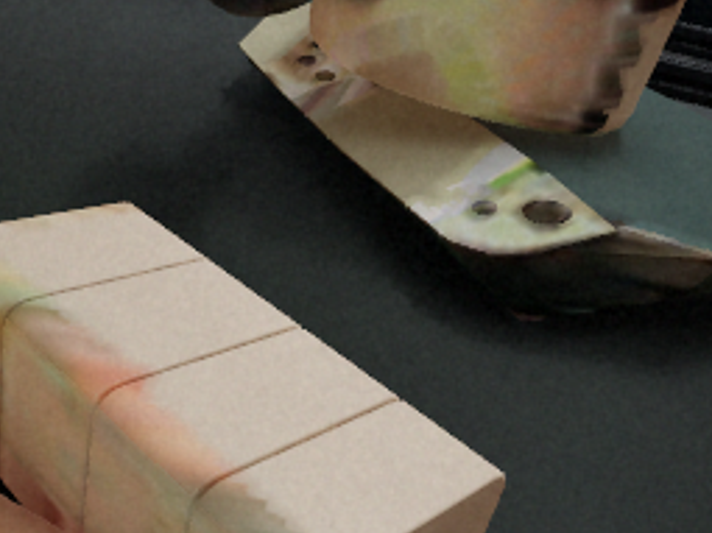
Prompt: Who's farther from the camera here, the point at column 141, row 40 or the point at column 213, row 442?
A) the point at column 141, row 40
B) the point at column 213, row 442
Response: A

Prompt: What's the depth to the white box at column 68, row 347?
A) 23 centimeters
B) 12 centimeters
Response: B

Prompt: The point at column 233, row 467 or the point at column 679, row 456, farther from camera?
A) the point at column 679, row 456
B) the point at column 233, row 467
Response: A

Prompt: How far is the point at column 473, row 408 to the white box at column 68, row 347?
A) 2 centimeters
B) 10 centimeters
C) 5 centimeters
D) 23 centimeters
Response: B

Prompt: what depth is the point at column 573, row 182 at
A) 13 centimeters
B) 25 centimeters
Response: B

